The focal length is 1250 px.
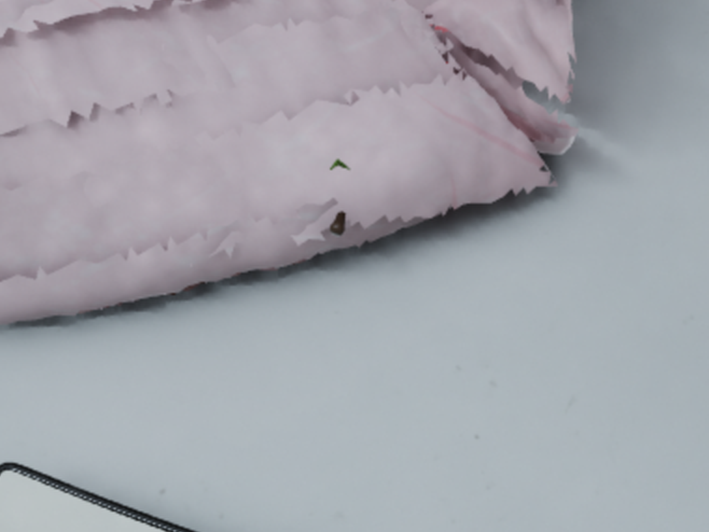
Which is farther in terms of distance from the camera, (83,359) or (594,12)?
(594,12)

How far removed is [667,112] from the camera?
1.773 ft

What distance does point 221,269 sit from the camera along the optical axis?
0.47 metres

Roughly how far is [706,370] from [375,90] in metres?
0.15

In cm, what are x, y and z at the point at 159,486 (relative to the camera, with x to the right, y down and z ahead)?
(-6.5, 7.3, 41.1)

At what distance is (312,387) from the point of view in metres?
0.44

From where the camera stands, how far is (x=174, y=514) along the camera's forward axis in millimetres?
402

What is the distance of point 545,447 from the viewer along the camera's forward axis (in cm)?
41.1

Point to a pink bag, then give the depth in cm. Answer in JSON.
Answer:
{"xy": [51, 77], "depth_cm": 43.0}

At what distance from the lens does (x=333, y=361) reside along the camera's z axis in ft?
1.47

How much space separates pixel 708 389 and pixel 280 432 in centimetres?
14.5

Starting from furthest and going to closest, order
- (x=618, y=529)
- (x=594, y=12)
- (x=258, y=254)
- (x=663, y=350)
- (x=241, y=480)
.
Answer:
(x=594, y=12)
(x=258, y=254)
(x=663, y=350)
(x=241, y=480)
(x=618, y=529)

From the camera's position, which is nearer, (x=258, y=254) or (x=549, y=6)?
(x=258, y=254)

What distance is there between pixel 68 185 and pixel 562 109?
0.735 ft

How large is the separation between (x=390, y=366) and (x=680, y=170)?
0.513ft

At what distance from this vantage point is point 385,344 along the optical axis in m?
0.45

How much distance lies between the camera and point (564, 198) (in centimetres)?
50.4

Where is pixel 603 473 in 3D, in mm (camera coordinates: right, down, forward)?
(80, 66, 401)
